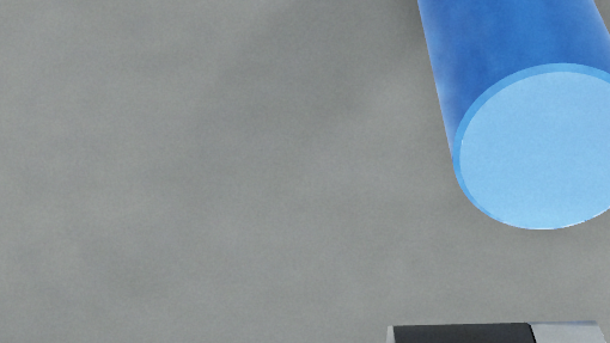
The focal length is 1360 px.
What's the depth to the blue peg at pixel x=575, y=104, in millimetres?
110 mm
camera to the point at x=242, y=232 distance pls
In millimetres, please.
179 mm
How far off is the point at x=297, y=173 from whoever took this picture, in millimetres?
174 mm
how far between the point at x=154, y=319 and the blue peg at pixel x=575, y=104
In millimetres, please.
90 mm
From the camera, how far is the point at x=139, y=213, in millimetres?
177 mm
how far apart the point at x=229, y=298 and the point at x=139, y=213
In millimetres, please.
18 mm
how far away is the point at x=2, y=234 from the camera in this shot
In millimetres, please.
178 mm
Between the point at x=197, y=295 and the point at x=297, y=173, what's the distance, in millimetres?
24 mm
